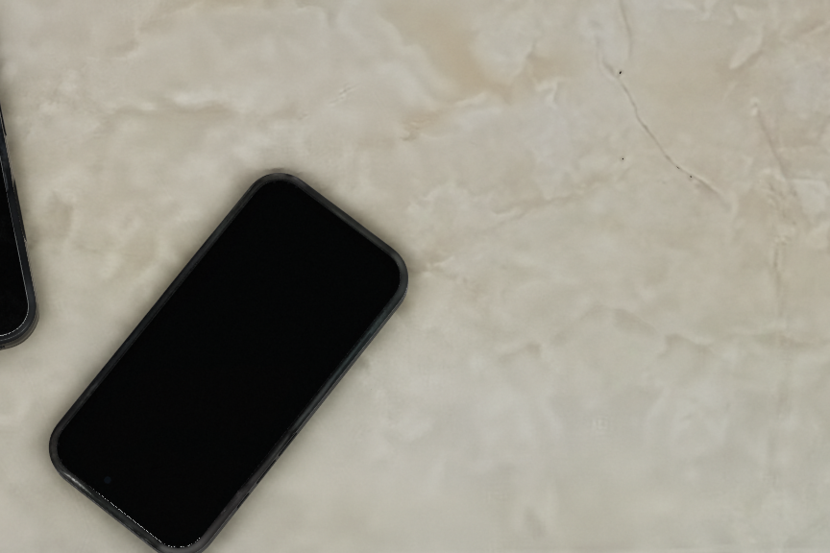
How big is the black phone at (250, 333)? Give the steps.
Real size ~ 14.5 cm
Edge pixels: (114, 505), (342, 218)
Size in pixels = sqrt((342 - 114)**2 + (505 - 218)**2) = 367 px
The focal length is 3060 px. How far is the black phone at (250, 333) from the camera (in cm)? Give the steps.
Depth = focal length * real size / size in pixels = 3060 * 14.5 / 367 = 120.9 cm
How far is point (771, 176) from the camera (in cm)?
123.1
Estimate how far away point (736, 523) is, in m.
1.197
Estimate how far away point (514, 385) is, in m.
1.213
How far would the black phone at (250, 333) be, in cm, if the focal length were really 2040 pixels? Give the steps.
Depth = focal length * real size / size in pixels = 2040 * 14.5 / 367 = 80.6 cm
